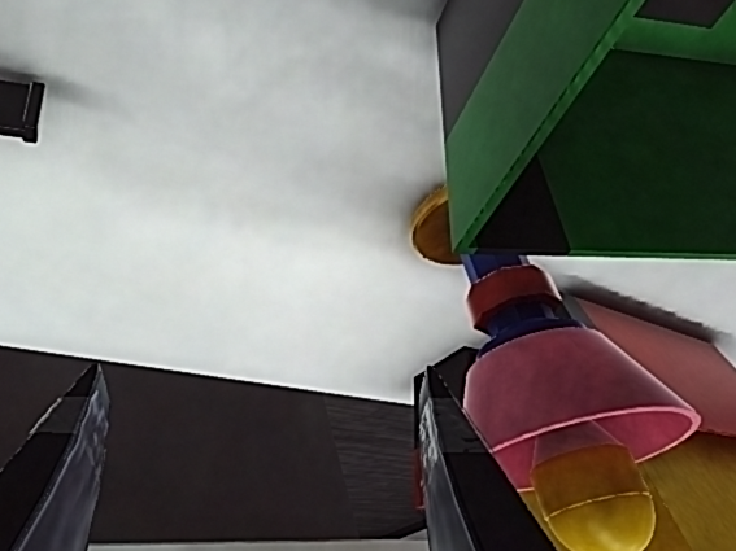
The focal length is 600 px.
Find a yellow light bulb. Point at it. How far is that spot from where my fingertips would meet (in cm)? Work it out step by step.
Where the fingertips would meet: at (262, 375), depth ≈ 11.3 cm
Yellow light bulb: at (567, 486), depth ≈ 16.0 cm
Ahead = object depth - fingertip depth = 16.0 - 11.3 = 4.7 cm
Right of the fingertips ≈ 7.8 cm
Down from the fingertips ≈ 4.2 cm
Total distance = sqrt(ahead^2 + right^2 + down^2) = sqrt(4.7^2 + 7.8^2 + 4.2^2) = 10.0 cm
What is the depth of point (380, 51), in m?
0.168
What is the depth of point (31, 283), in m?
0.228
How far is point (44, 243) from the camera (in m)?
0.211
